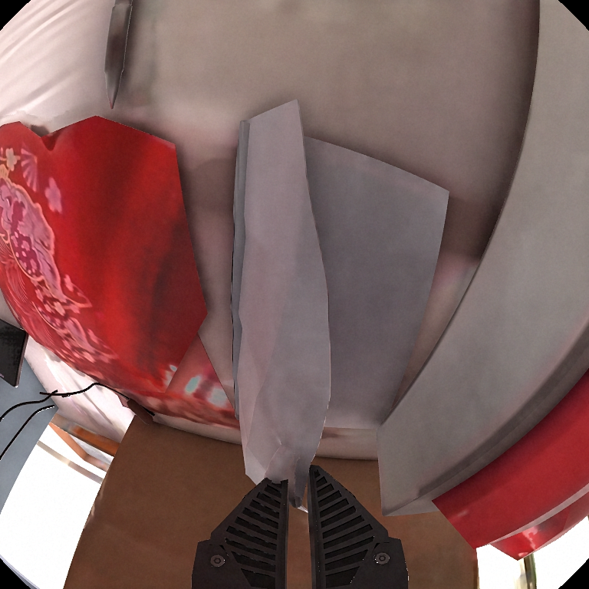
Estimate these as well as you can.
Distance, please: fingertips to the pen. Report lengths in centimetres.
21cm
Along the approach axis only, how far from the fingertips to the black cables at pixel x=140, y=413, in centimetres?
12cm
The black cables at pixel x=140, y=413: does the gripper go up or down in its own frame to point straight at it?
down
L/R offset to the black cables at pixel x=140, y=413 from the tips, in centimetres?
16cm to the left
